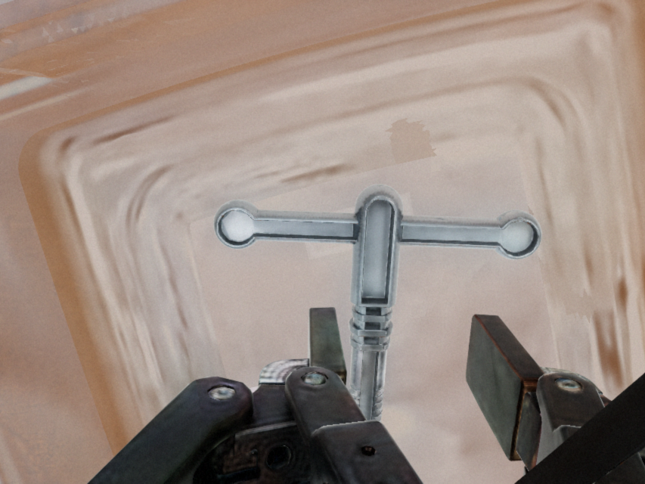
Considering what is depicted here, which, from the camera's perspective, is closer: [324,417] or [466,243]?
[324,417]

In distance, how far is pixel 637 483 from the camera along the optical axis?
0.295 ft

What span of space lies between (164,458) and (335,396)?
0.034 metres

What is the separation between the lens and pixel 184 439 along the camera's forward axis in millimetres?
100

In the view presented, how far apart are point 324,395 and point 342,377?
0.049ft

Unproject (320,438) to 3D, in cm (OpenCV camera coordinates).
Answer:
(0.0, 3.2, 9.6)

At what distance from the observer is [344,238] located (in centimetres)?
21.1

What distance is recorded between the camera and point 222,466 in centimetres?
11.4

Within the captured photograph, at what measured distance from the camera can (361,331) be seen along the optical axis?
0.218 m

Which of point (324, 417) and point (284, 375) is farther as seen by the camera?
point (284, 375)

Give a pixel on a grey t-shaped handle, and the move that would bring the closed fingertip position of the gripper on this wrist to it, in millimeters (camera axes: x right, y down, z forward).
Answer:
[378,234], offset (-1, -32, 43)

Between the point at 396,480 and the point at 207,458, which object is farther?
the point at 207,458

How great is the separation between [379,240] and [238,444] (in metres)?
0.114

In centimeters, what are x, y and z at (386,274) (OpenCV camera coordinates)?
(2.3, 1.2, 21.7)

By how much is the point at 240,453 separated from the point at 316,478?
0.021 meters

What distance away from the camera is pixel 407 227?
0.212m

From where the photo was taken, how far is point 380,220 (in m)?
0.211

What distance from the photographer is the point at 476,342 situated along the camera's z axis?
16.2 centimetres
